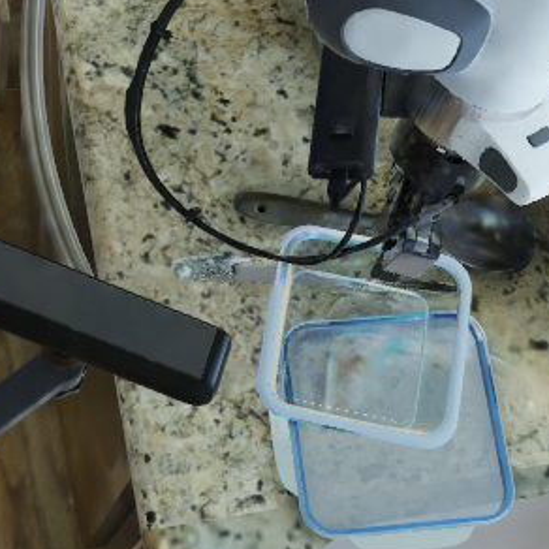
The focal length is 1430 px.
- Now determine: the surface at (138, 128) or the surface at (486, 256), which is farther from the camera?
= surface at (486, 256)
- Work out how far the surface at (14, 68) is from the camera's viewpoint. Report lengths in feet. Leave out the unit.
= 6.4
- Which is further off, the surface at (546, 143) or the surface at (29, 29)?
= surface at (29, 29)
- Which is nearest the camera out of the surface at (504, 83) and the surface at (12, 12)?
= surface at (504, 83)
